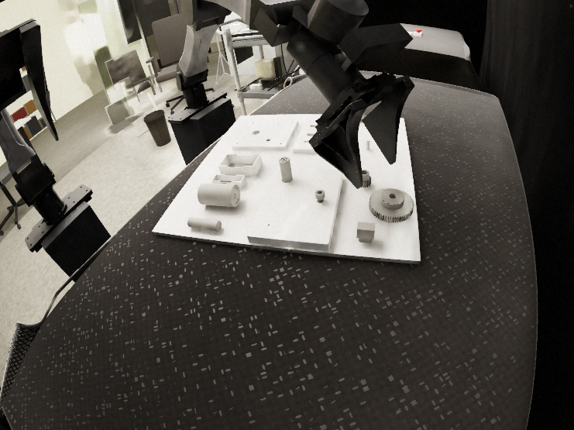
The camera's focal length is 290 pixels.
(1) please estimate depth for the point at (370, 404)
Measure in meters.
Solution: 0.216
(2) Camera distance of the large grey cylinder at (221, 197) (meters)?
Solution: 0.411
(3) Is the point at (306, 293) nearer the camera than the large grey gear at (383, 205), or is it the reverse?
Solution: point at (306, 293)
